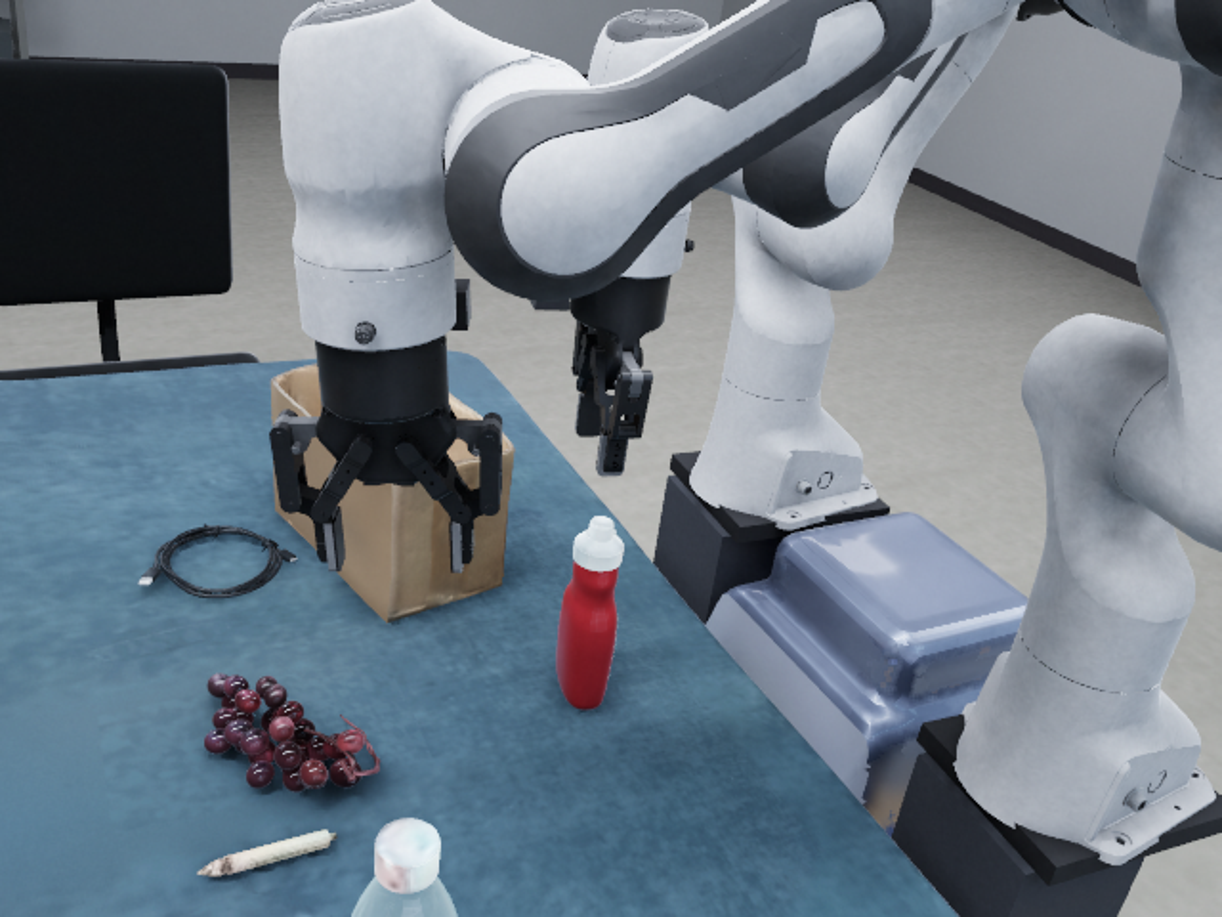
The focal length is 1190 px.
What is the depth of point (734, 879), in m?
0.884
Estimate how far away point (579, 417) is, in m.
1.002
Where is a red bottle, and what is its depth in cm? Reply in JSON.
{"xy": [585, 644], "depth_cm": 99.3}
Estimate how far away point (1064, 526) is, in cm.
88.2
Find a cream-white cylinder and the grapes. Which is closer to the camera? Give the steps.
Cream-white cylinder: at (241, 864), depth ~ 82.8 cm
Grapes: at (231, 717), depth ~ 93.9 cm
Comparison: 82.8 < 93.9
Closer to the camera: cream-white cylinder
